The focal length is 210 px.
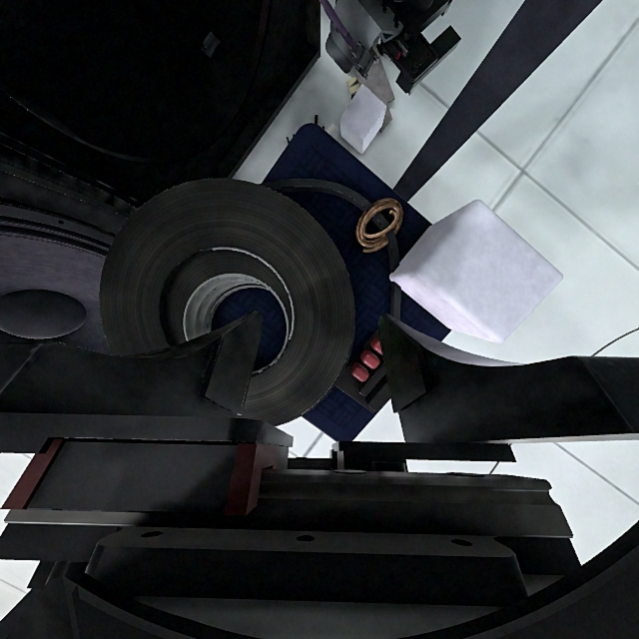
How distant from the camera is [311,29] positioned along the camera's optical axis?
0.43 m

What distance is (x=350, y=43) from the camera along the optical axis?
0.689 feet

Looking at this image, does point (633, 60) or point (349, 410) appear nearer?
point (349, 410)

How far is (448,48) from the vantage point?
0.27 m

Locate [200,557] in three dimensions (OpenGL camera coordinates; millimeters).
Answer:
(-13, -26, -23)

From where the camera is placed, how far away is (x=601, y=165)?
0.51 meters

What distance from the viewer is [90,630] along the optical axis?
0.009m

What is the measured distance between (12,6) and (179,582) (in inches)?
33.56

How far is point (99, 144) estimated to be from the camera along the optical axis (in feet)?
1.59

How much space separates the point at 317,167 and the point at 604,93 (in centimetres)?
83.6

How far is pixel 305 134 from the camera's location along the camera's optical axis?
19.6 cm

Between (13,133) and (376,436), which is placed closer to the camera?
(13,133)

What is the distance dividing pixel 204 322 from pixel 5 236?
0.32 metres

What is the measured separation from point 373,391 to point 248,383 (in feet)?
0.46

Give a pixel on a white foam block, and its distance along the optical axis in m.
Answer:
[456, 260], 0.147 m

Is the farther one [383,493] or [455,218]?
[455,218]

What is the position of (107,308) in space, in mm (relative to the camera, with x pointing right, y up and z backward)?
(-192, 10, -188)

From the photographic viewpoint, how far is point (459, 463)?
63.2 centimetres
